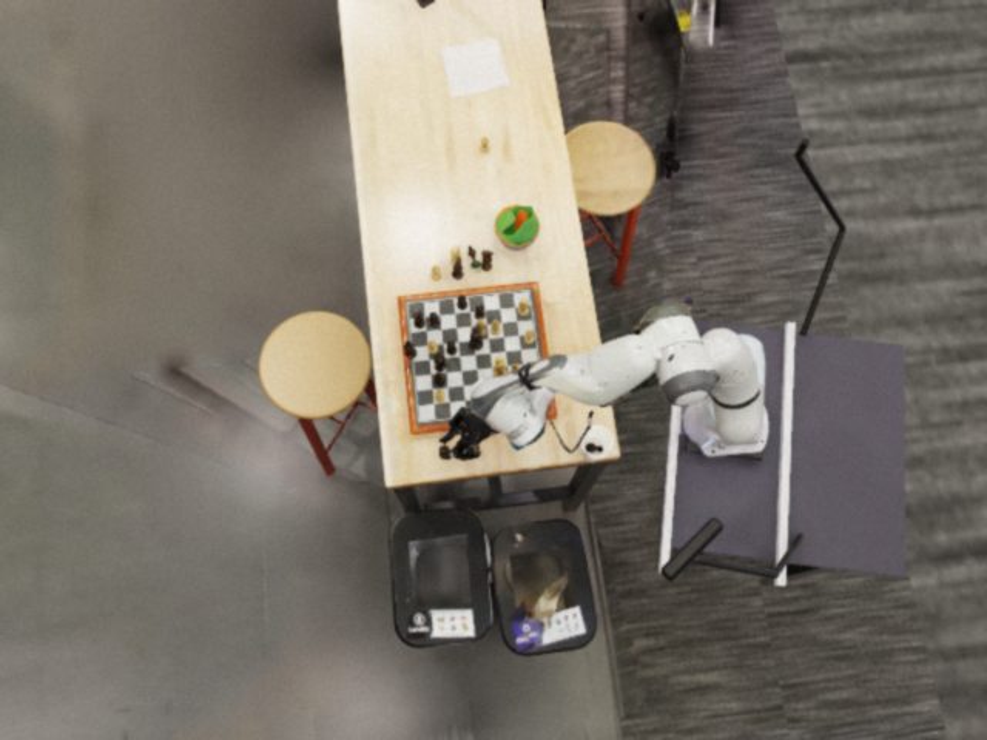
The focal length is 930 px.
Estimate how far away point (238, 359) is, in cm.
345.8
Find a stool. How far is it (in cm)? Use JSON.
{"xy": [605, 173], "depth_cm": 294.8}
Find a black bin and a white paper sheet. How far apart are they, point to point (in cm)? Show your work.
Black bin: pixel (434, 622), depth ≈ 268.2 cm
White paper sheet: pixel (464, 73), depth ≈ 268.4 cm
Offset in the image plane ≈ 158.2 cm
Depth offset = 268.4 - 268.2 = 0.2 cm
Total distance = √(offset in the image plane² + depth offset²) = √(158.2² + 0.2²) = 158.2 cm
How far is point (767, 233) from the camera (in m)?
3.640
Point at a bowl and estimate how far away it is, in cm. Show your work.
Pixel: (505, 225)
Opposite edges: (496, 225), (538, 225)
Size in the image = 538 - 496 = 42 px
Actual size ≈ 11.0 cm
Distance = focal length × actual size / size in the image = 930 × 11.0 / 42 = 243.6 cm
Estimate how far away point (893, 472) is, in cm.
249.7
